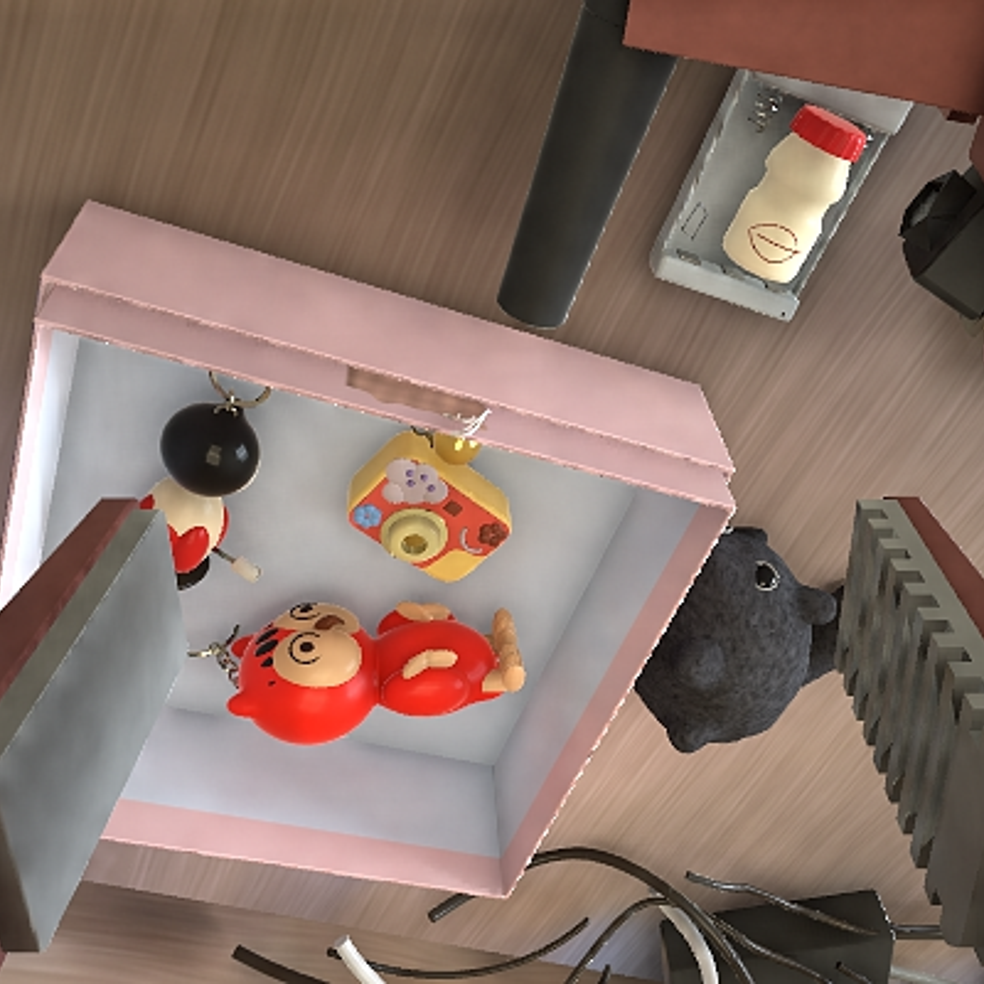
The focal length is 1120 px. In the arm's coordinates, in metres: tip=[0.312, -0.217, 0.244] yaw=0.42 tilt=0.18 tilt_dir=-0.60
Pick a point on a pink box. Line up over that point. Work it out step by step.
Pink box: at (102, 259)
Spot straight below the gripper: (446, 34)
Offset right in the picture ≈ -0.094 m
Offset up in the picture ≈ -0.046 m
Picture right, in the arm's axes = (cos(yaw), sin(yaw)) = (cos(0.42), sin(0.42)) = (0.913, 0.408)
Picture up, in the arm's axes = (-sin(yaw), cos(yaw)) = (-0.408, 0.913)
Move = offset right · picture right + offset up · picture up = -0.094 · (0.913, 0.408) + (-0.046) · (-0.408, 0.913) = (-0.067, -0.080) m
New position = tip + move = (0.312, -0.217) + (-0.067, -0.080) = (0.245, -0.297) m
Length of the move = √((-0.067)² + (-0.080)²) = 0.104 m
Lined up before the move (within 0.02 m)? 0.104 ≥ 0.02, so no
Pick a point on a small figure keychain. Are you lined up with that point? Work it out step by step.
Small figure keychain: at (190, 448)
Spot straight below the gripper: (446, 34)
Offset right in the picture ≈ -0.083 m
Offset up in the picture ≈ -0.110 m
Picture right, in the arm's axes = (cos(yaw), sin(yaw)) = (cos(0.42), sin(0.42)) = (0.913, 0.408)
Picture up, in the arm's axes = (-sin(yaw), cos(yaw)) = (-0.408, 0.913)
Move = offset right · picture right + offset up · picture up = -0.083 · (0.913, 0.408) + (-0.110) · (-0.408, 0.913) = (-0.031, -0.134) m
New position = tip + move = (0.312, -0.217) + (-0.031, -0.134) = (0.281, -0.351) m
Length of the move = √((-0.031)² + (-0.134)²) = 0.138 m
Lined up (within 0.02 m)? 0.138 ≥ 0.02, so no
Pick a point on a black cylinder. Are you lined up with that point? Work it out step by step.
Black cylinder: at (601, 102)
Spot straight below the gripper: (446, 34)
Offset right in the picture ≈ 0.029 m
Offset up in the picture ≈ 0.009 m (measured parallel to the ground, though from here the point appears below the landing spot)
Picture right, in the arm's axes = (cos(yaw), sin(yaw)) = (cos(0.42), sin(0.42)) = (0.913, 0.408)
Picture up, in the arm's axes = (-sin(yaw), cos(yaw)) = (-0.408, 0.913)
Move = offset right · picture right + offset up · picture up = 0.029 · (0.913, 0.408) + 0.009 · (-0.408, 0.913) = (0.023, 0.020) m
New position = tip + move = (0.312, -0.217) + (0.023, 0.020) = (0.335, -0.197) m
Length of the move = √(0.023² + 0.020²) = 0.030 m
Lined up (within 0.02 m)? 0.030 ≥ 0.02, so no
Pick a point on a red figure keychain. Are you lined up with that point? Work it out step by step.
Red figure keychain: at (301, 667)
Spot straight below the gripper: (446, 34)
Offset right in the picture ≈ -0.059 m
Offset up in the picture ≈ -0.189 m
Picture right, in the arm's axes = (cos(yaw), sin(yaw)) = (cos(0.42), sin(0.42)) = (0.913, 0.408)
Picture up, in the arm's axes = (-sin(yaw), cos(yaw)) = (-0.408, 0.913)
Move = offset right · picture right + offset up · picture up = -0.059 · (0.913, 0.408) + (-0.189) · (-0.408, 0.913) = (0.023, -0.197) m
New position = tip + move = (0.312, -0.217) + (0.023, -0.197) = (0.335, -0.414) m
Length of the move = √(0.023² + (-0.197)²) = 0.198 m
Lined up (within 0.02 m)? 0.198 ≥ 0.02, so no
